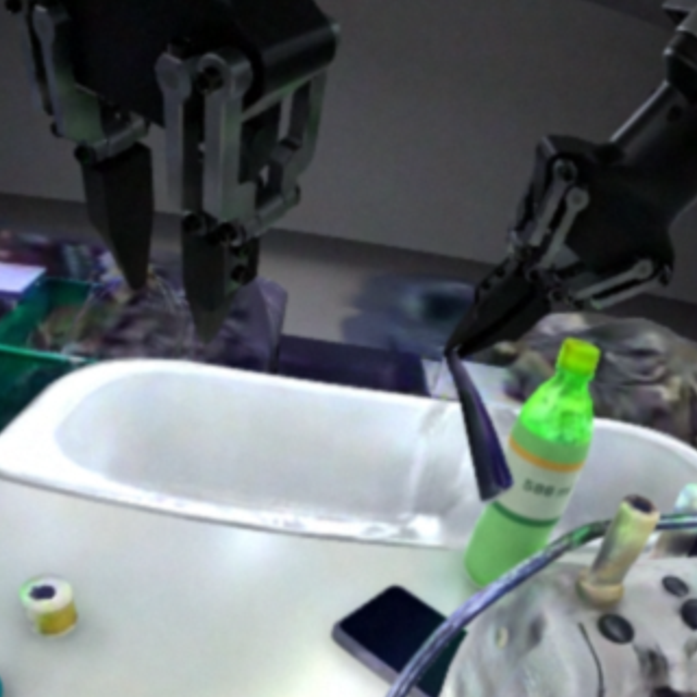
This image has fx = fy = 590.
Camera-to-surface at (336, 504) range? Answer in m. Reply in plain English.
Looks like 0.872 metres.
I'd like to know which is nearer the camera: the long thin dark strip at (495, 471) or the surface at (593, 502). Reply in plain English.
That would be the long thin dark strip at (495, 471).
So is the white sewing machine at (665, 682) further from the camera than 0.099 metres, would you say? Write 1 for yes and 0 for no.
1
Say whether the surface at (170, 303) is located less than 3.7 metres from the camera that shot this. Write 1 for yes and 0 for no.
1
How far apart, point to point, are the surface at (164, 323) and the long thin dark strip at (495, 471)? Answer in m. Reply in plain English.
Just about 1.535 metres.
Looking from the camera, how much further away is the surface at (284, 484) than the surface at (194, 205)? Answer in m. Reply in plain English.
Something like 0.719 metres.
